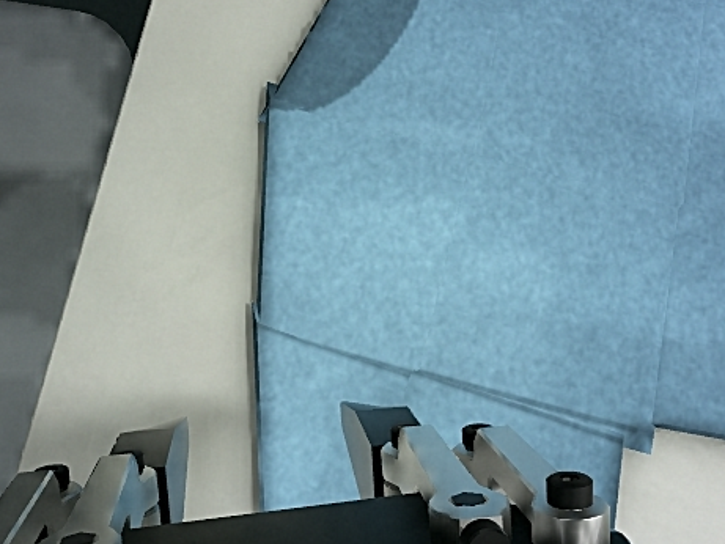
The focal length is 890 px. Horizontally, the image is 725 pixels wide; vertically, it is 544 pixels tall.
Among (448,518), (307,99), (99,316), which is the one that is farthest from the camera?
(307,99)

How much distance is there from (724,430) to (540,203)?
89mm

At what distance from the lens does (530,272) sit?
280 millimetres

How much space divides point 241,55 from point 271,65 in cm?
1.0

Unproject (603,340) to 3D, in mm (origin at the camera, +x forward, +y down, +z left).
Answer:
(278, 21, -75)

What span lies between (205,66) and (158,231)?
0.190 feet

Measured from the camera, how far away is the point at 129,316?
0.871ft

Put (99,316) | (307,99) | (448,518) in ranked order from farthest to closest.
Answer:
(307,99) → (99,316) → (448,518)

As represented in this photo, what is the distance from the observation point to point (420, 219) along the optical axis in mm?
280

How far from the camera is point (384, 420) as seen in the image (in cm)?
18.7

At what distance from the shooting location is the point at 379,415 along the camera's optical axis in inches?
7.52

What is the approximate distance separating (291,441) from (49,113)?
63.2cm

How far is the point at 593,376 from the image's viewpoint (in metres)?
0.28

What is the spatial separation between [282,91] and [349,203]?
0.04m

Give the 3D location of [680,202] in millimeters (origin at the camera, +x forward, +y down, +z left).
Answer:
(294, -23, -103)

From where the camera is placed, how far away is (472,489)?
0.12m

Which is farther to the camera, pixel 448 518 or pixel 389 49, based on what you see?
pixel 389 49

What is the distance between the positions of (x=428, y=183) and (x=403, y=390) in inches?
2.62

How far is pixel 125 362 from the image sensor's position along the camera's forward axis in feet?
0.86

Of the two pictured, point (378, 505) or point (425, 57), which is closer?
point (378, 505)

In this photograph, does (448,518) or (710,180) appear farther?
(710,180)

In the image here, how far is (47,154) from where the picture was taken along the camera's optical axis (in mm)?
789

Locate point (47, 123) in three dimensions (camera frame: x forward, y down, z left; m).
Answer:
(0.796, -0.134, 0.284)
